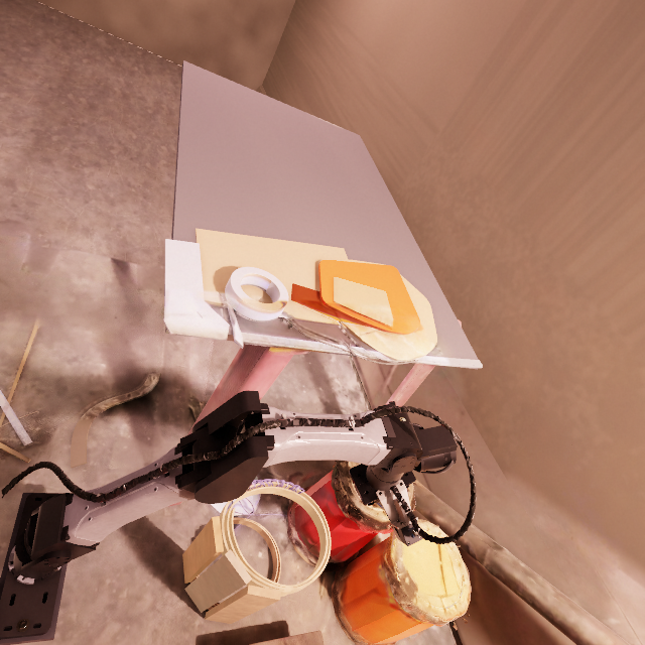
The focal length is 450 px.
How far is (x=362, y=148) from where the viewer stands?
138.5 centimetres

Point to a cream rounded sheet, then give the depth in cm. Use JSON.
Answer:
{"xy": [404, 347], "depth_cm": 74.4}

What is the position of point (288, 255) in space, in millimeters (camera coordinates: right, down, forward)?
(-58, -115, 775)

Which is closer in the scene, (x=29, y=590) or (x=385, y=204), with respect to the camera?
(x=29, y=590)

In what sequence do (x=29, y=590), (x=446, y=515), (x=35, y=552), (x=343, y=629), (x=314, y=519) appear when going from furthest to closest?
(x=446, y=515)
(x=343, y=629)
(x=314, y=519)
(x=29, y=590)
(x=35, y=552)

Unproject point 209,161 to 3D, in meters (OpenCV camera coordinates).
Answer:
(-0.220, -0.312, 0.874)

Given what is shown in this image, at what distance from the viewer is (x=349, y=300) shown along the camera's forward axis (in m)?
0.744

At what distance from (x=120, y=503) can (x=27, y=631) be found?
248 mm

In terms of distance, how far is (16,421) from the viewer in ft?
2.991

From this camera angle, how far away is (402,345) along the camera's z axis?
2.444 feet

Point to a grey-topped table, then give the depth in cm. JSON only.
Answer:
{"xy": [293, 154], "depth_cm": 109.7}

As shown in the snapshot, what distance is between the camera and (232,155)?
93.8 cm

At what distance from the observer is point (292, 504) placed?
3.475 feet

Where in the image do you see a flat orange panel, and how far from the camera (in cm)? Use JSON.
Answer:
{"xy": [404, 323], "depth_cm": 78.5}

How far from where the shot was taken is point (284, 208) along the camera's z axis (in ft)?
2.926

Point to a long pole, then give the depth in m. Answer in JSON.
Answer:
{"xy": [530, 586], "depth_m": 0.867}

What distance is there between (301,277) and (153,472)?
1.199 feet

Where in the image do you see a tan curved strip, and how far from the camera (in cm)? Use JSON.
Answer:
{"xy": [81, 435], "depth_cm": 94.2}

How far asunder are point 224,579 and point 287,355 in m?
0.369

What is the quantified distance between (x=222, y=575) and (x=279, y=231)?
58.0 cm

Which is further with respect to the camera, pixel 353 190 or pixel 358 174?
pixel 358 174

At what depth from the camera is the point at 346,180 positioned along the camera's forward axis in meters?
1.143
